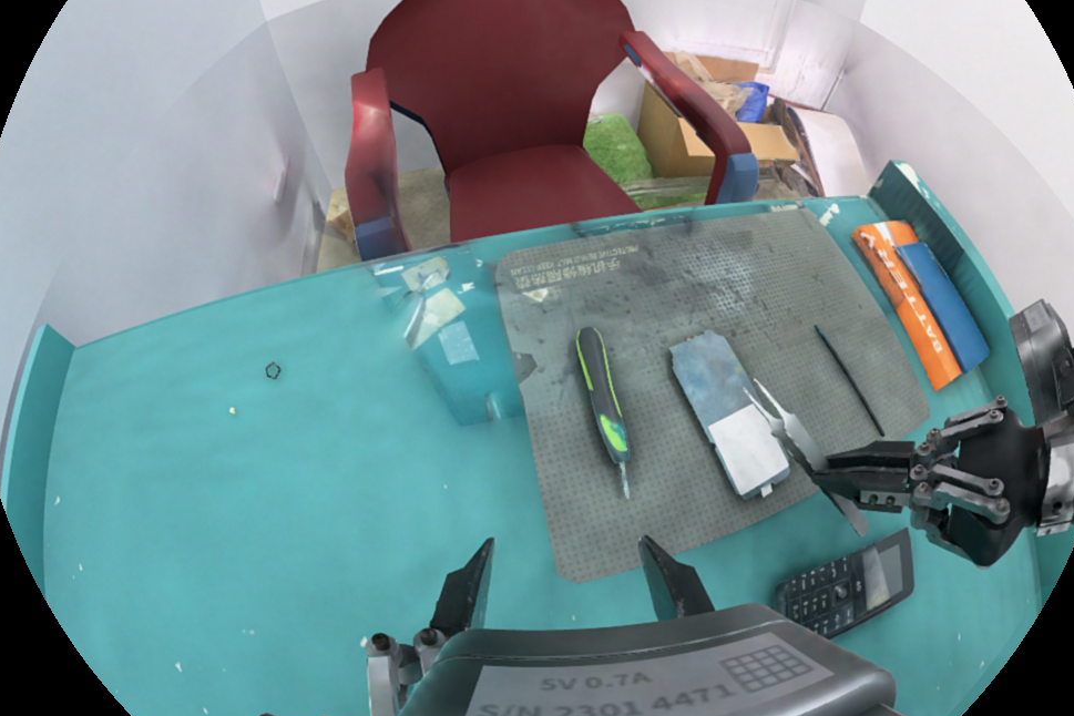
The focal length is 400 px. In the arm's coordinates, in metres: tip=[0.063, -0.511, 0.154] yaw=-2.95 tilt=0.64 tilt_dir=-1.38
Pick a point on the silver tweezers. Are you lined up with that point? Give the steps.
Silver tweezers: pixel (807, 459)
Spot straight below the gripper: (561, 541)
Error right in the image ≈ 0.139 m
Error up in the image ≈ 0.029 m
Image right, in the arm's axes = (cos(yaw), sin(yaw)) = (cos(-2.95), sin(-2.95)) = (-0.982, -0.190)
Image up, in the arm's axes = (-sin(yaw), cos(yaw)) = (0.190, -0.982)
Move = error right · image right + error up · image up = 0.139 · (-0.982, -0.190) + 0.029 · (0.190, -0.982) = (-0.131, -0.055) m
New position = tip + move = (0.063, -0.511) + (-0.131, -0.055) = (-0.068, -0.566) m
Length of the move = √((-0.131)² + (-0.055)²) = 0.142 m
Lined up (within 0.02 m)? 0.142 ≥ 0.02, so no
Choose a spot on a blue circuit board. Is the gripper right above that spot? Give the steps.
Blue circuit board: pixel (718, 366)
Spot straight below the gripper: (561, 541)
Error right in the image ≈ 0.111 m
Error up in the image ≈ 0.109 m
Image right, in the arm's axes = (cos(yaw), sin(yaw)) = (cos(-2.95), sin(-2.95)) = (-0.982, -0.190)
Image up, in the arm's axes = (-sin(yaw), cos(yaw)) = (0.190, -0.982)
Move = error right · image right + error up · image up = 0.111 · (-0.982, -0.190) + 0.109 · (0.190, -0.982) = (-0.088, -0.128) m
New position = tip + move = (0.063, -0.511) + (-0.088, -0.128) = (-0.025, -0.639) m
Length of the move = √((-0.088)² + (-0.128)²) = 0.155 m
Lined up (within 0.02 m)? 0.155 ≥ 0.02, so no
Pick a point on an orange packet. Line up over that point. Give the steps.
Orange packet: pixel (914, 320)
Spot straight below the gripper: (561, 541)
Error right in the image ≈ 0.354 m
Error up in the image ≈ 0.142 m
Image right, in the arm's axes = (cos(yaw), sin(yaw)) = (cos(-2.95), sin(-2.95)) = (-0.982, -0.190)
Image up, in the arm's axes = (-sin(yaw), cos(yaw)) = (0.190, -0.982)
Move = error right · image right + error up · image up = 0.354 · (-0.982, -0.190) + 0.142 · (0.190, -0.982) = (-0.321, -0.207) m
New position = tip + move = (0.063, -0.511) + (-0.321, -0.207) = (-0.258, -0.718) m
Length of the move = √((-0.321)² + (-0.207)²) = 0.382 m
Lined up already (within 0.02 m)? 0.382 ≥ 0.02, so no
